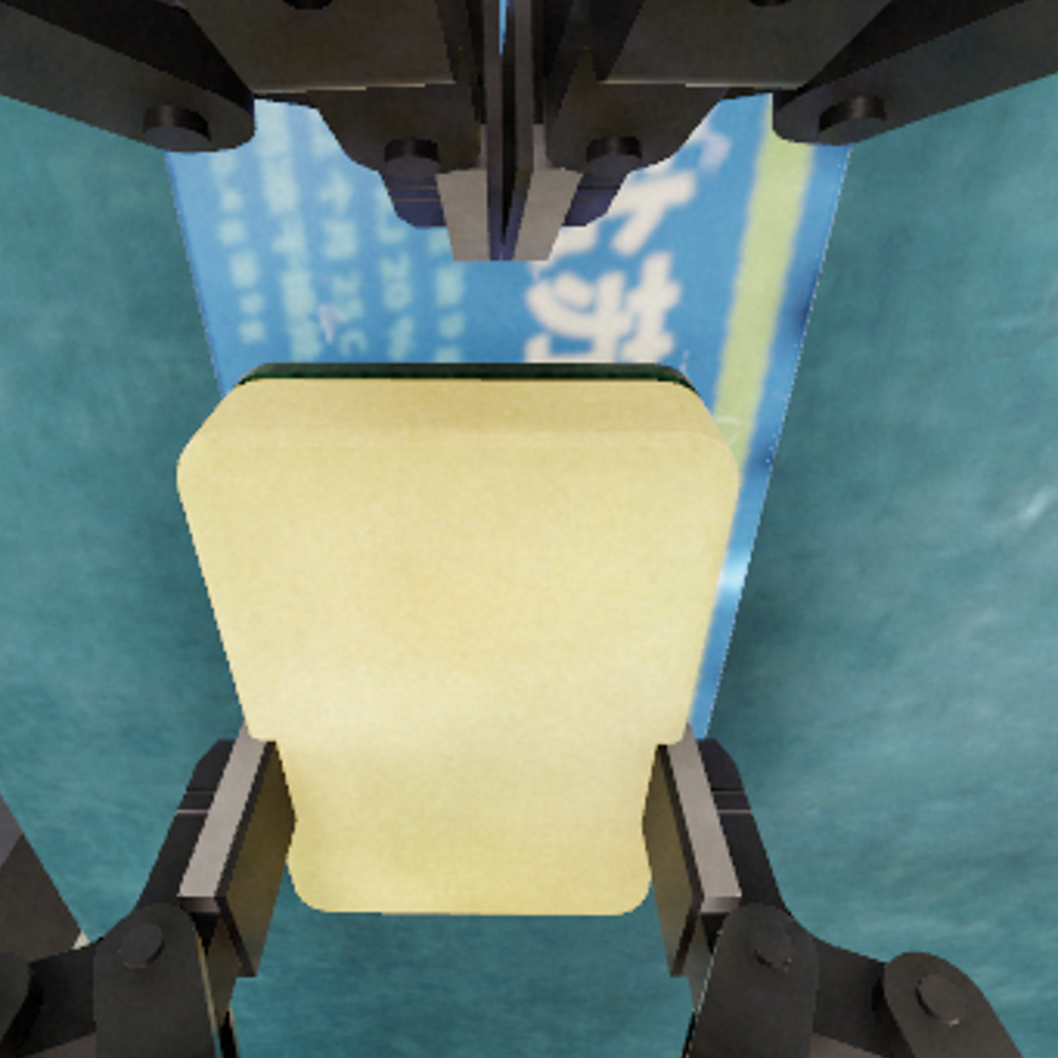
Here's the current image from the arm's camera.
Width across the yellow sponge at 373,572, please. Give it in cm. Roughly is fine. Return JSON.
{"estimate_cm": 7}

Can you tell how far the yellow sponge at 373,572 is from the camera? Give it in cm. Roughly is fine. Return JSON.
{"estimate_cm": 10}

